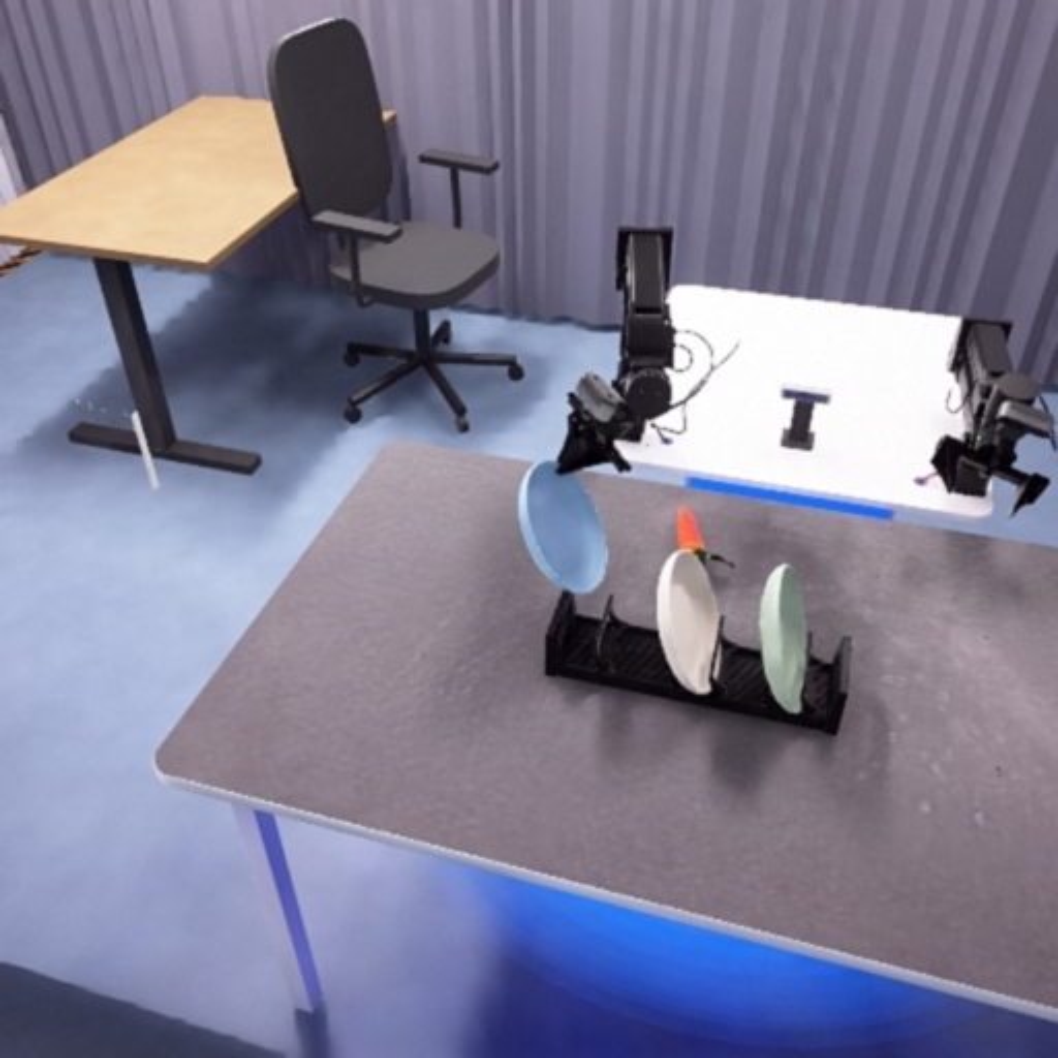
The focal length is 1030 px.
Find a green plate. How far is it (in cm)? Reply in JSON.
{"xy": [784, 612], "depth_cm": 145.4}
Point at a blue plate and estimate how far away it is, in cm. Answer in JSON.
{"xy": [554, 517], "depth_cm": 149.2}
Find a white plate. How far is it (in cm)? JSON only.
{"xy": [687, 577], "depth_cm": 147.0}
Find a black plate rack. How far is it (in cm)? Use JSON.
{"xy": [823, 701], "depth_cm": 141.8}
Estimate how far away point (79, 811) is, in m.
2.205
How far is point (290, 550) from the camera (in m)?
2.869
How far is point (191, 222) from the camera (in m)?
2.824
